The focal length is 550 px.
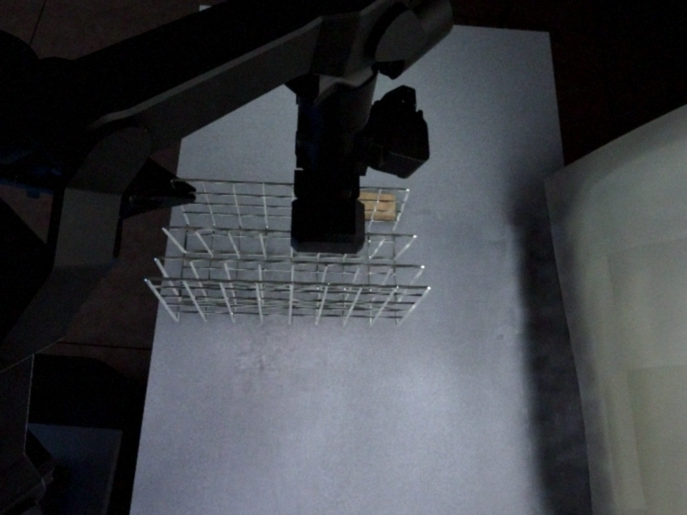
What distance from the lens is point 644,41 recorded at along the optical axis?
6.243ft

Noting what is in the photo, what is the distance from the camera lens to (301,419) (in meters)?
0.588

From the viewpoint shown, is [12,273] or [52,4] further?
[52,4]

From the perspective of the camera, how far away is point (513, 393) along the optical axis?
0.623m

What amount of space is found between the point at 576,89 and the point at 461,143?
1263 mm

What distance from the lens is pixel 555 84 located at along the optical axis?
178.7cm

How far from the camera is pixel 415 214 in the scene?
0.697 metres

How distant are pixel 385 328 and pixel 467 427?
139 millimetres

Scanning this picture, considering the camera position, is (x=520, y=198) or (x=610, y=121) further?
(x=610, y=121)

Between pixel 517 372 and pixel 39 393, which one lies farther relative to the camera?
pixel 39 393

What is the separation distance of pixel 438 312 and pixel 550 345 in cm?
13.7

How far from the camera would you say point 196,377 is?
0.593m

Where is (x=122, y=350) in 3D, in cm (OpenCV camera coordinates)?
(-53.2, 22.3, 132.7)

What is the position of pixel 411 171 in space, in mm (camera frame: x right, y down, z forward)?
(59, -75, 479)

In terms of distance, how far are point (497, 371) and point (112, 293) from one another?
41.74 inches

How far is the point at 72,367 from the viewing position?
1071mm

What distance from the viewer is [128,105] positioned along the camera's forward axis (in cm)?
23.0
